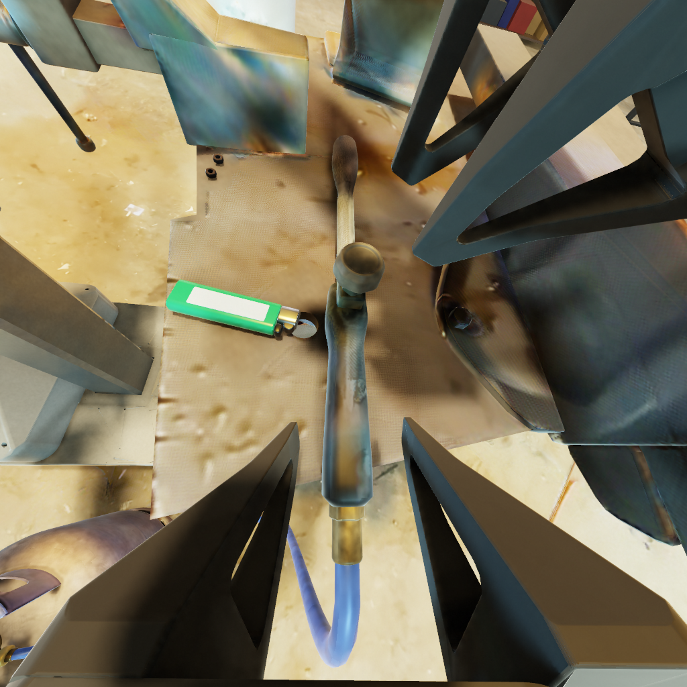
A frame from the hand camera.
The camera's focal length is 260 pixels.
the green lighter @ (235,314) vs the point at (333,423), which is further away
the green lighter @ (235,314)
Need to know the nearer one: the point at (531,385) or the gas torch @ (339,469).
the gas torch @ (339,469)
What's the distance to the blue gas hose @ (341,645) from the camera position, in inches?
about 4.4 inches
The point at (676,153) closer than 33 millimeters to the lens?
no
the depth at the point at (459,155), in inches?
about 4.4 inches
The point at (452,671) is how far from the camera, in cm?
about 6.6 centimeters
